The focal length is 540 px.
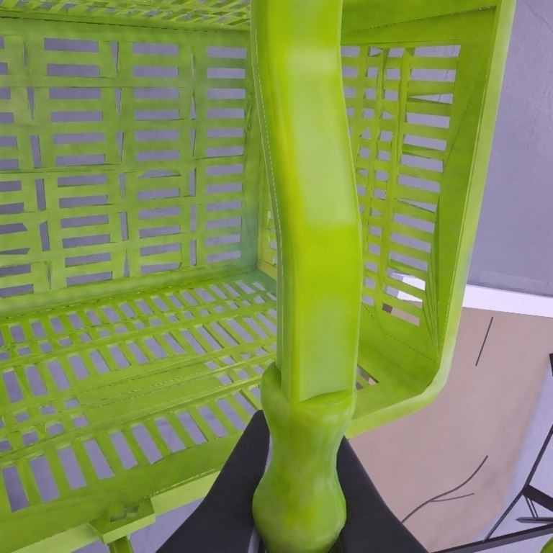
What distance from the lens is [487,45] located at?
27.4cm

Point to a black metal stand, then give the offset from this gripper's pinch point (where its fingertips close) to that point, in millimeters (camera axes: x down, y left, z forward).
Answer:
(504, 538), offset (668, -604, 1336)

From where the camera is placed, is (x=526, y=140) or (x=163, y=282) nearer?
(x=163, y=282)

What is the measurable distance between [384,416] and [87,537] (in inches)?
6.81

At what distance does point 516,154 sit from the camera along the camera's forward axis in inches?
46.65

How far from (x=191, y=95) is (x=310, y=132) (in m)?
0.35

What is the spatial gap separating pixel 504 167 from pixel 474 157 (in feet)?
3.17

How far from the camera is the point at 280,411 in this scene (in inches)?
2.39

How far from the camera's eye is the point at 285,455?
6.4 centimetres

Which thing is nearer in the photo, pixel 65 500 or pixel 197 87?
pixel 65 500

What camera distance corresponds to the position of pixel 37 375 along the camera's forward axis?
0.58 metres

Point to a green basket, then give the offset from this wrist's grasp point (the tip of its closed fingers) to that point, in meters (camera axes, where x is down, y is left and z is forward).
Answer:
[281, 100], offset (-0.049, 0.003, -0.057)

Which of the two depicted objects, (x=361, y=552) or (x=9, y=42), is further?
(x=9, y=42)

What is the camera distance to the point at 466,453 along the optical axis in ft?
4.69

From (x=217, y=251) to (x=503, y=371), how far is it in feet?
4.04

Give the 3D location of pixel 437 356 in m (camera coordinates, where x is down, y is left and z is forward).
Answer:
(0.050, -0.100, 0.338)

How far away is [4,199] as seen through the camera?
1.090 feet

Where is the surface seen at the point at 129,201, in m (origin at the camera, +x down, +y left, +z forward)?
(-0.052, 0.102, 0.377)

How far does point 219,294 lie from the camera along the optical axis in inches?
28.55
